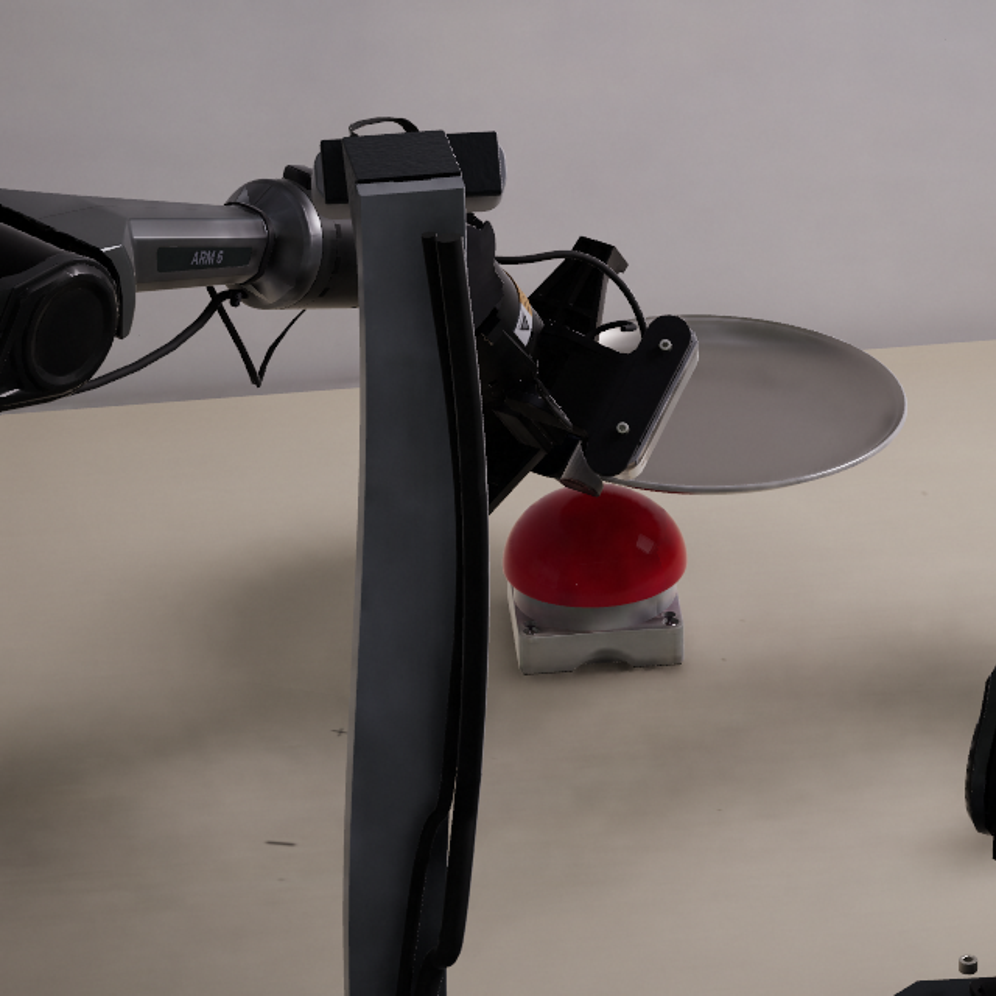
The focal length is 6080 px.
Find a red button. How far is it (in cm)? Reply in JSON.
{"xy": [617, 567], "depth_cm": 296.2}
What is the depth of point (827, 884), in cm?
280.6
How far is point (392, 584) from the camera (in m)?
2.419
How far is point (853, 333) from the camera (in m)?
3.302
